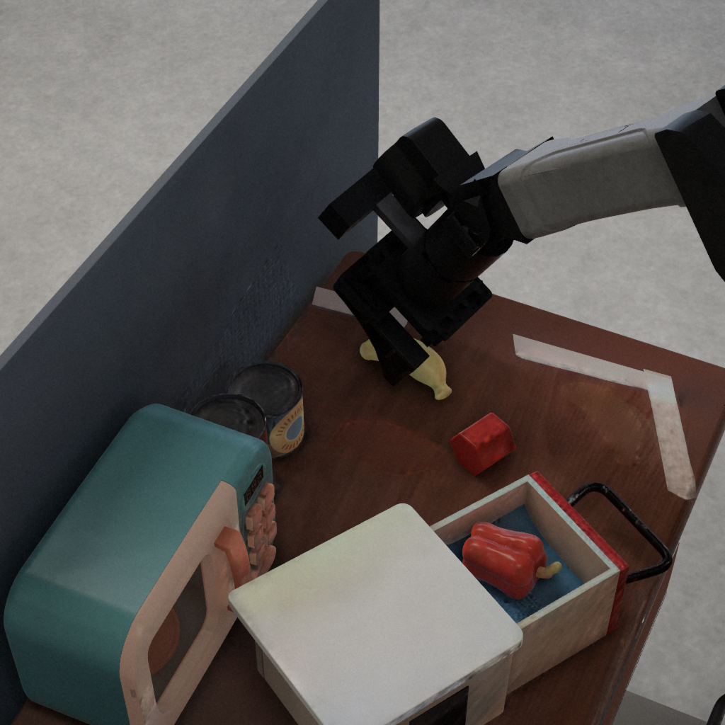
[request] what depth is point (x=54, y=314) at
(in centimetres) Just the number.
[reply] 100.3
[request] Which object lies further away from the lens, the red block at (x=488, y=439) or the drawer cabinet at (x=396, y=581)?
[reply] red block
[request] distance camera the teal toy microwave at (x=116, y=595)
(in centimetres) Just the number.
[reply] 100.8
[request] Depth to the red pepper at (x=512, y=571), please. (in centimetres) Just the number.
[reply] 110.8
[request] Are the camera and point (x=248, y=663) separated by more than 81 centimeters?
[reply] yes
